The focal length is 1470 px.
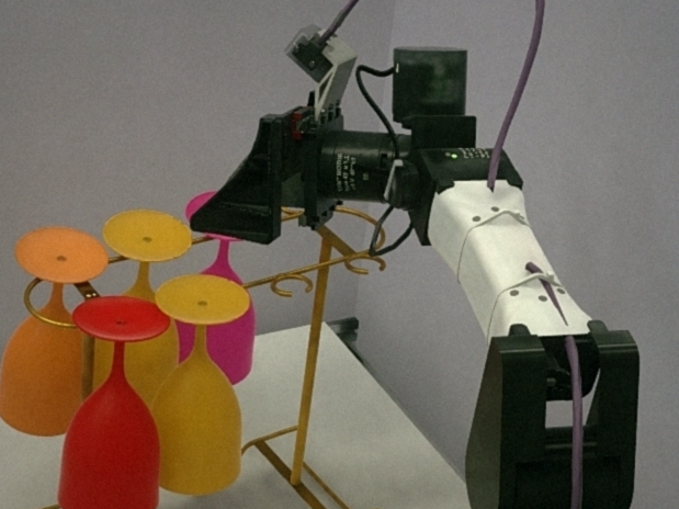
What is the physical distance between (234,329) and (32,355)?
187 mm

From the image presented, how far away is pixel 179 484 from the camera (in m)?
1.208

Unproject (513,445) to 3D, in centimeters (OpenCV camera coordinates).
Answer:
(10.6, 11.6, 89.7)

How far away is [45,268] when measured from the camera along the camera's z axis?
3.880 feet

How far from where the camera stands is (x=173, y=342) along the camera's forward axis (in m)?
1.287

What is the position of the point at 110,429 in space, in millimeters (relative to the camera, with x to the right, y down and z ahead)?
(-178, 136, 1141)

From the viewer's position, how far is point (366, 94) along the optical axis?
114.1 cm

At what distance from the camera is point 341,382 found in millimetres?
1675

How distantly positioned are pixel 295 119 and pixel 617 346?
1.151 ft

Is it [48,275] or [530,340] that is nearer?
[530,340]

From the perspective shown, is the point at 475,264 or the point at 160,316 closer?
the point at 475,264

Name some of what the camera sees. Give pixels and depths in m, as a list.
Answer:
- red wine glass (117, 420): 1.143 m
- gold wine glass rack (304, 493): 1.427 m
- yellow wine glass (137, 234): 1.242 m

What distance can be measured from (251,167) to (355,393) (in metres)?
0.576

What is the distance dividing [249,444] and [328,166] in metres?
0.423

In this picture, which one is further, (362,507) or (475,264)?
(362,507)

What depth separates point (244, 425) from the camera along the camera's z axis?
5.212 feet

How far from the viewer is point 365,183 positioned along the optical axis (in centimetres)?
115.7

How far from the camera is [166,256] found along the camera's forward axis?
1219 millimetres
